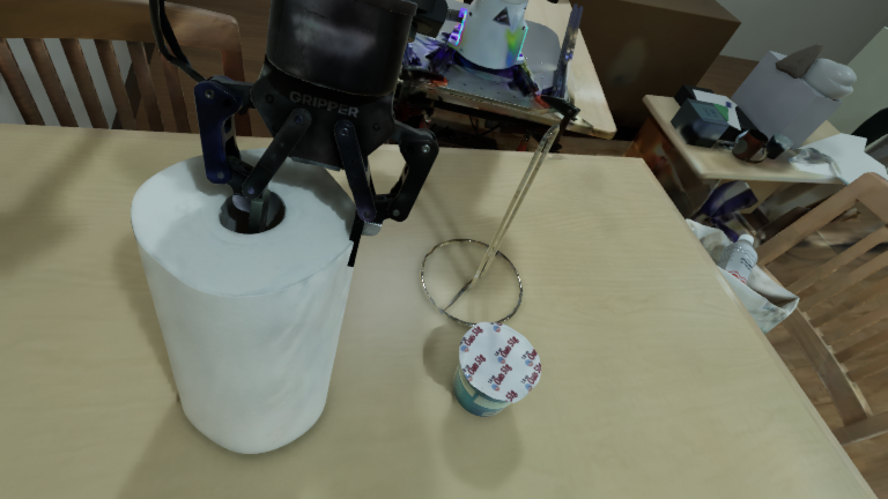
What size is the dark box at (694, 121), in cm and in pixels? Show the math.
Physical size ≈ 18.5 cm
Opposite edges: (679, 108), (717, 139)
Size in pixels = √((717 - 679)² + (139 - 108)²) = 49 px
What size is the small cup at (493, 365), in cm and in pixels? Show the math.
Physical size ≈ 11.1 cm
Opposite edges: (458, 401), (523, 336)
Size in pixels = √((523 - 458)² + (401 - 336)²) = 92 px
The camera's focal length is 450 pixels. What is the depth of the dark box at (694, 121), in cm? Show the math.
Depth = focal length × physical size / size in pixels = 450 × 18.5 / 49 = 169.9 cm
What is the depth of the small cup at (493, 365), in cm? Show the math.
Depth = focal length × physical size / size in pixels = 450 × 11.1 / 92 = 54.3 cm
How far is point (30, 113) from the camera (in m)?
0.781
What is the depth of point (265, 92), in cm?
25.6
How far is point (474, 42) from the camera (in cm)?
101.3
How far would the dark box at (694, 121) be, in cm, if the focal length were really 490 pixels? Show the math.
Depth = focal length × physical size / size in pixels = 490 × 18.5 / 49 = 185.0 cm
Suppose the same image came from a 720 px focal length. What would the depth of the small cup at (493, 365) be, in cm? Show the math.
Depth = focal length × physical size / size in pixels = 720 × 11.1 / 92 = 86.9 cm
